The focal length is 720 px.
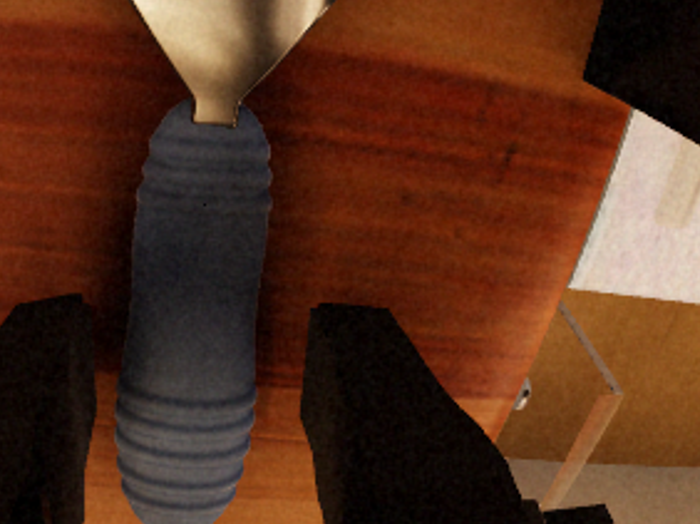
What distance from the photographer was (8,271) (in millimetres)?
103

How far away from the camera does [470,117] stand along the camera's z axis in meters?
0.105

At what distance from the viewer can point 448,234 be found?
0.114 meters

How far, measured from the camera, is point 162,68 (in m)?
0.092

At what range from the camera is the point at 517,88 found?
104mm

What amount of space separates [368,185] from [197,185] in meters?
0.029

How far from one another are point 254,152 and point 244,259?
1.9 cm

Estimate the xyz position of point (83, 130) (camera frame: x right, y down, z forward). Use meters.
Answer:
(-0.037, -0.019, 0.094)

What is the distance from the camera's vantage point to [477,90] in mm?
103

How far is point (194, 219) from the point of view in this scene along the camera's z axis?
9.3 centimetres

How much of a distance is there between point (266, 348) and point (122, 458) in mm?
30

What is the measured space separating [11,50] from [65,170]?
0.019 metres

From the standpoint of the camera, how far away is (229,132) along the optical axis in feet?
0.276

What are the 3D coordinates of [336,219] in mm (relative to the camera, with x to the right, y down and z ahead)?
(-2, -6, 109)

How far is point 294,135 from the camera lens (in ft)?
0.331

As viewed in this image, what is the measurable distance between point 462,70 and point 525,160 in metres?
0.018

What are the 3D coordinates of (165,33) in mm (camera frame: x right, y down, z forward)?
(-20, -25, 75)
